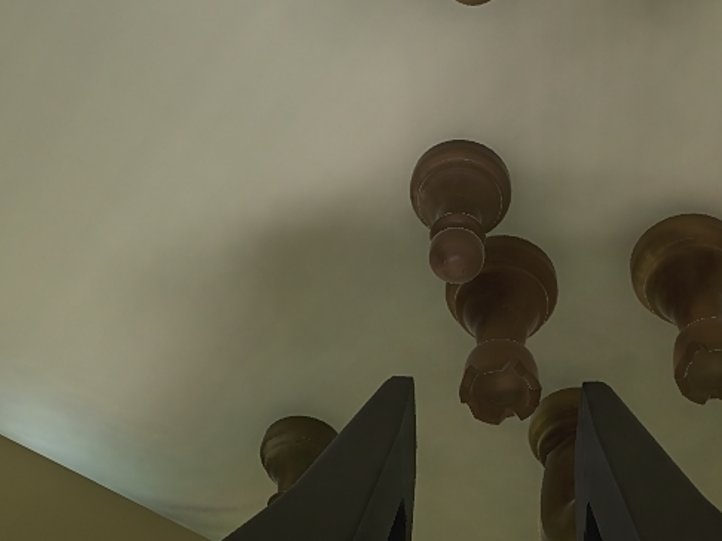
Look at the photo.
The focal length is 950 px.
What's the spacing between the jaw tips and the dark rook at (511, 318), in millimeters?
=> Approx. 13 millimetres
